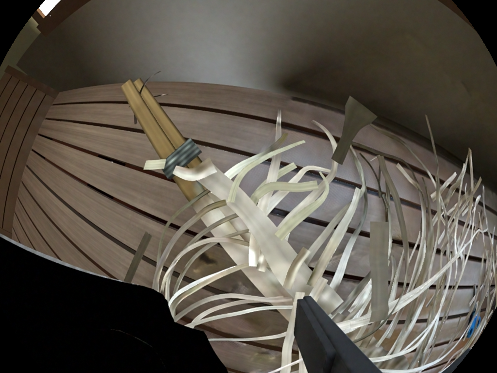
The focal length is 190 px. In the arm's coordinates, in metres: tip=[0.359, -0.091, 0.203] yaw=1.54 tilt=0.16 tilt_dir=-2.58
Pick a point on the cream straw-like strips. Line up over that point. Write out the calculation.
Cream straw-like strips: pixel (217, 191)
Spot straight below the gripper: (248, 267)
Offset right in the image ≈ -0.020 m
Offset up in the image ≈ 0.078 m
Image right, in the arm's axes = (cos(yaw), sin(yaw)) = (cos(1.54), sin(1.54)) = (0.031, 1.000)
Image up, in the arm's axes = (-sin(yaw), cos(yaw)) = (-1.000, 0.031)
Move = offset right × image right + offset up × image up = -0.020 × (0.031, 1.000) + 0.078 × (-1.000, 0.031) = (-0.079, -0.018) m
Target = tip + move = (0.359, -0.091) + (-0.079, -0.018) = (0.280, -0.109) m
Length of the move = √((-0.079)² + (-0.018)²) = 0.081 m
Lined up already (within 0.02 m)? 0.081 ≥ 0.02, so no
